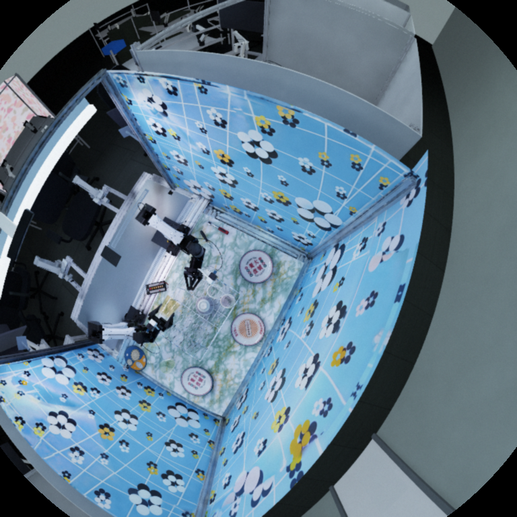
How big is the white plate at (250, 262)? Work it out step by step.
Real size ≈ 19.6 cm
Edge pixels: (256, 249), (256, 283)
Size in the image = 283 − 249 = 34 px
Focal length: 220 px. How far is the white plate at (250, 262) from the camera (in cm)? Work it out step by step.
Depth = focal length × real size ÷ size in the image = 220 × 19.6 ÷ 34 = 126.8 cm
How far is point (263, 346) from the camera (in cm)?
122.5
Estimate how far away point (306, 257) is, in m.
1.319
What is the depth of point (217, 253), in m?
1.298
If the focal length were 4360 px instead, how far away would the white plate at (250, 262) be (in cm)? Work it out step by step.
Depth = focal length × real size ÷ size in the image = 4360 × 19.6 ÷ 34 = 2513.4 cm
